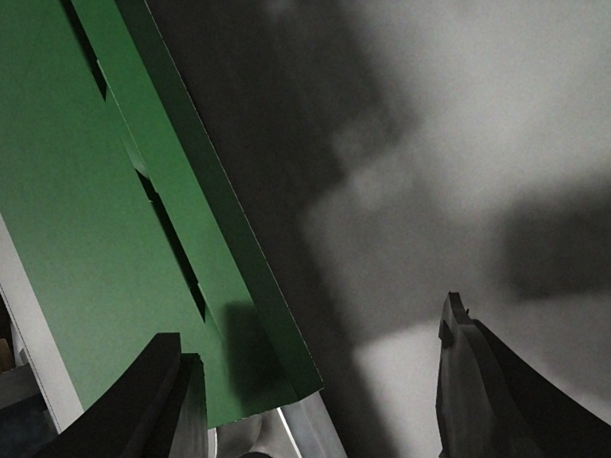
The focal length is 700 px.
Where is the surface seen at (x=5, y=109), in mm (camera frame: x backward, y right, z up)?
(-189, -80, 32)

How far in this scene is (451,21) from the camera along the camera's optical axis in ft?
0.41

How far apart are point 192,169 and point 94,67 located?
1.49 inches

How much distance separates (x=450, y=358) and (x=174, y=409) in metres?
0.04

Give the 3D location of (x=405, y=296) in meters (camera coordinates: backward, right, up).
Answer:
(-0.154, 0.022, -0.015)

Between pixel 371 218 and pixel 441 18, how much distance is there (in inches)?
1.83

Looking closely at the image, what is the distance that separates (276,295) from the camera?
12.0 centimetres

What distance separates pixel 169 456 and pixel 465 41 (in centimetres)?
8.4

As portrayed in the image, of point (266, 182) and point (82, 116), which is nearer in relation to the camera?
point (82, 116)

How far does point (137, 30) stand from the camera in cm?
12.5

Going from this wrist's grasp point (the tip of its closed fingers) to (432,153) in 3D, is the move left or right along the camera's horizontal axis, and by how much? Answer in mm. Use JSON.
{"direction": "right", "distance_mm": 22}

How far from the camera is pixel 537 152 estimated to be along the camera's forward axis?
119mm

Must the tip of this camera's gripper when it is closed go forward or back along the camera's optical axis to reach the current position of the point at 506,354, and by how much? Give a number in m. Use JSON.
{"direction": "back", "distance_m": 0.023}

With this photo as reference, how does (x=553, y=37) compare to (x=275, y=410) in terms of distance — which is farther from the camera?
(x=275, y=410)

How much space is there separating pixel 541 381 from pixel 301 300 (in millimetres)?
96

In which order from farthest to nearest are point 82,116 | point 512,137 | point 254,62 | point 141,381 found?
point 254,62 > point 82,116 > point 512,137 > point 141,381

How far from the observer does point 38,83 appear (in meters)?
0.16

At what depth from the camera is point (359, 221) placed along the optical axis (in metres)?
0.16

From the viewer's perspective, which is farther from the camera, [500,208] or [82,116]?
[82,116]

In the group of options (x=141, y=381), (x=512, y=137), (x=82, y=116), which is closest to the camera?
(x=141, y=381)

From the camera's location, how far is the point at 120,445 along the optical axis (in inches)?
3.31

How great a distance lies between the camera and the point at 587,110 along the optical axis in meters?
0.11

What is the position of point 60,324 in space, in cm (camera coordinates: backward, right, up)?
(-20.5, -7.1, -2.8)

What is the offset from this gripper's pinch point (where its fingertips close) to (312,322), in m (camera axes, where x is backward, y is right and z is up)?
(-0.057, -0.001, 0.002)

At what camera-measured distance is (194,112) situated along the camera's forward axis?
0.410ft

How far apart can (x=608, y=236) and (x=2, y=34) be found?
146 mm

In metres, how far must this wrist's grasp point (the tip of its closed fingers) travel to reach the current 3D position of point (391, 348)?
0.04
